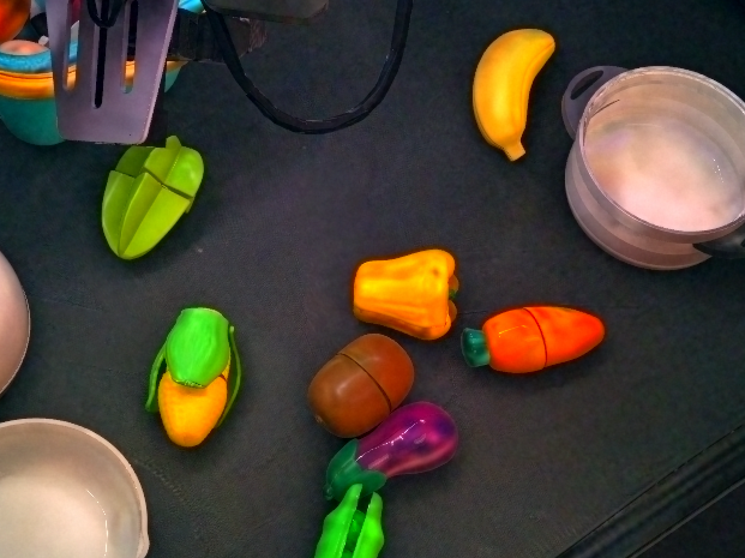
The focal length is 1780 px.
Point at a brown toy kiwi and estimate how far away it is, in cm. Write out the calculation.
Location: (398, 370)
Endpoints: (357, 338), (407, 392)
Span in pixels = √((407 - 357)² + (392 - 338)²) = 74 px
Actual span ≈ 4.1 cm
Distance from the camera = focal length · actual span / span in pixels = 1780 · 4.1 / 74 = 98.6 cm
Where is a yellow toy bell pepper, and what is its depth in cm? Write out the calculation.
Location: (380, 292)
Endpoints: (354, 288), (449, 288)
Span in pixels = 449 - 354 = 95 px
Actual span ≈ 5.5 cm
Distance from the camera = focal length · actual span / span in pixels = 1780 · 5.5 / 95 = 103.1 cm
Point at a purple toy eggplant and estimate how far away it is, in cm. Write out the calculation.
Location: (415, 427)
Endpoints: (326, 474), (454, 423)
Span in pixels = √((454 - 326)² + (474 - 423)²) = 138 px
Actual span ≈ 7.6 cm
Distance from the camera = focal length · actual span / span in pixels = 1780 · 7.6 / 138 = 98.0 cm
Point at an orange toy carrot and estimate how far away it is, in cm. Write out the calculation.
Location: (497, 343)
Endpoints: (464, 355), (541, 336)
Span in pixels = √((541 - 464)² + (355 - 336)²) = 79 px
Actual span ≈ 4.5 cm
Distance from the camera = focal length · actual span / span in pixels = 1780 · 4.5 / 79 = 101.4 cm
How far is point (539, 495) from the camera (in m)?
1.003
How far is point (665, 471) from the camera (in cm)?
101.9
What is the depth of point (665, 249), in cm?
105.0
